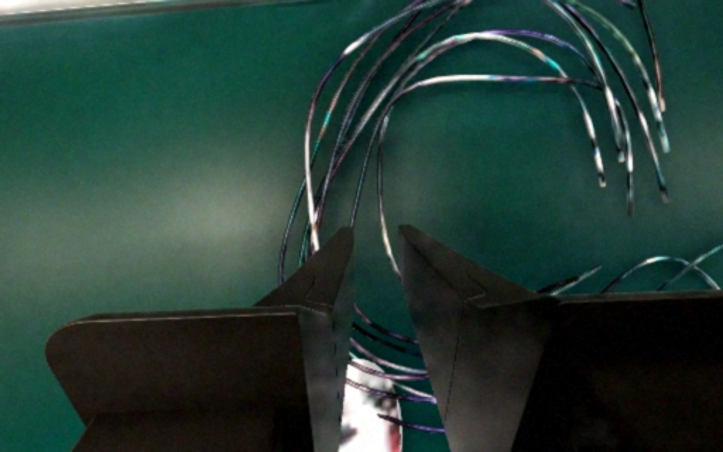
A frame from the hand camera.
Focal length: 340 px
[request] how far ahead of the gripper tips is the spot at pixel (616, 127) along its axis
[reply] The spot at pixel (616, 127) is 0.039 m ahead.
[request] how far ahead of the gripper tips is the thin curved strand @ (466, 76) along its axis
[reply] The thin curved strand @ (466, 76) is 0.051 m ahead.
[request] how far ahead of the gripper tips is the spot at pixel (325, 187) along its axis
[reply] The spot at pixel (325, 187) is 0.034 m ahead.
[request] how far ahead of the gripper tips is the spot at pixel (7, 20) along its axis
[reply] The spot at pixel (7, 20) is 0.074 m ahead.
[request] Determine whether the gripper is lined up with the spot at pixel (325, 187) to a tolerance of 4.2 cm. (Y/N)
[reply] Y.
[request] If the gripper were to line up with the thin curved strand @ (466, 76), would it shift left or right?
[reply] I'm going with right.
